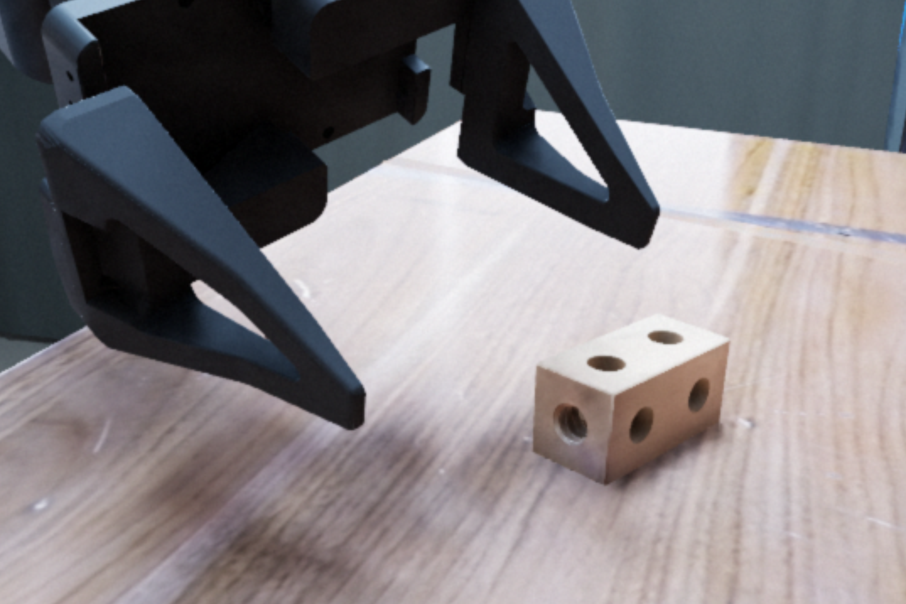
How wide does the hand have to open to take the wooden block (millimeters)? Just the number.
42
What length does the wooden block have (millimeters)? Just the number.
68
Estimate how far from the lens the wooden block is. Use millimeters. Just the number.
306
